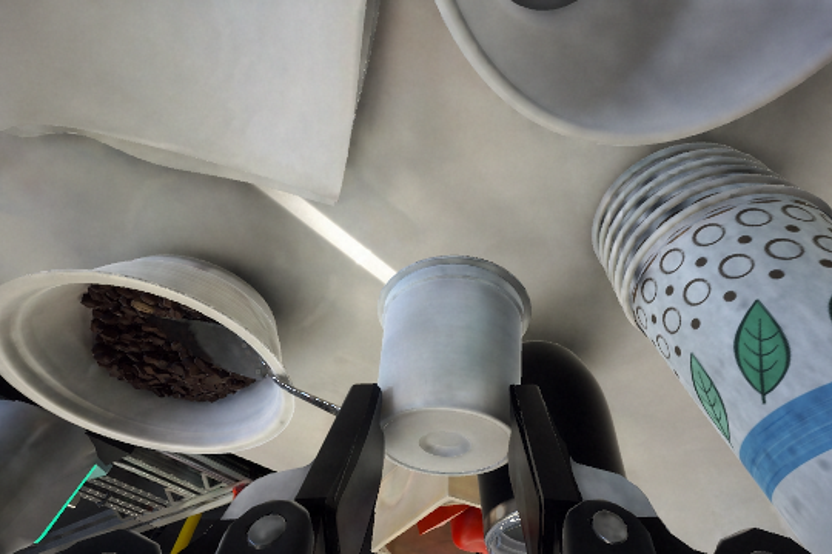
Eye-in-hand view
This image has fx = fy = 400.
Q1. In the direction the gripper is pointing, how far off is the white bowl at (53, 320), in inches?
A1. 4.7 in

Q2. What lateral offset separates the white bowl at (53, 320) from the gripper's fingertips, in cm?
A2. Left by 22.3 cm

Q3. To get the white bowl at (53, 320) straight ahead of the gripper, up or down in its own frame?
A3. Down

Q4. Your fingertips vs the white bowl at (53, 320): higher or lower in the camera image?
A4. Lower

